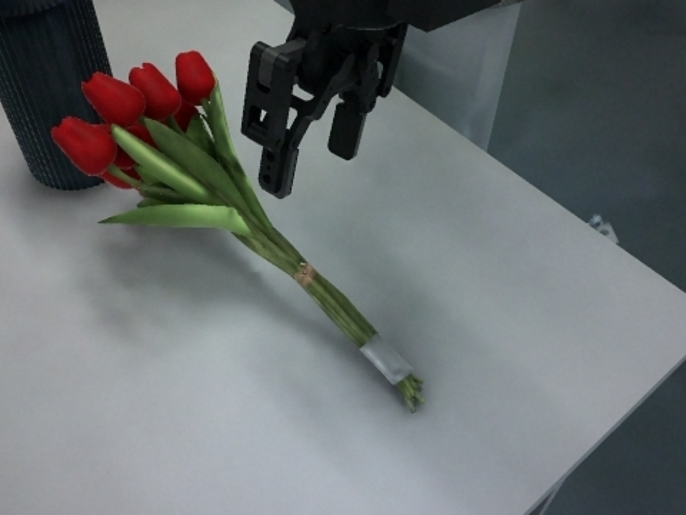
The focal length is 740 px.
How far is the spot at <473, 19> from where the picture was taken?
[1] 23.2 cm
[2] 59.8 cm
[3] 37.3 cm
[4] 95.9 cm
[4] 95.9 cm
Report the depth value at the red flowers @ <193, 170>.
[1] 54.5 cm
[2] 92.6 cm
[1] 54.5 cm
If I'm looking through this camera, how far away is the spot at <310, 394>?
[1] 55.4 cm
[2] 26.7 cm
[1] 55.4 cm
